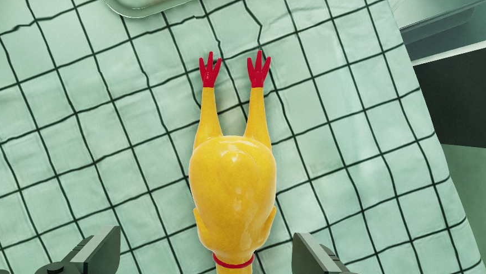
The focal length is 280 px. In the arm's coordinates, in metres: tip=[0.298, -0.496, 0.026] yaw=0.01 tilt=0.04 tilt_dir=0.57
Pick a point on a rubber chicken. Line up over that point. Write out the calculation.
Rubber chicken: pixel (221, 218)
Where the gripper would land: (204, 198)
Gap right in the picture ≈ 0.013 m
Gap up in the picture ≈ -0.014 m
Picture right, in the arm's axes = (cos(yaw), sin(yaw)) = (cos(0.01), sin(0.01)) = (1.000, 0.010)
Picture up, in the arm's axes = (-sin(yaw), cos(yaw)) = (-0.010, 1.000)
Move = gap right × picture right + gap up × picture up = 0.013 × (1.000, 0.010) + (-0.014) × (-0.010, 1.000) = (0.013, -0.014) m
Target = tip + move = (0.298, -0.496) + (0.013, -0.014) = (0.311, -0.510) m
Distance to move = √(0.013² + (-0.014)²) = 0.019 m
Lined up to begin with (within 0.02 m)? 0.019 < 0.02, so yes
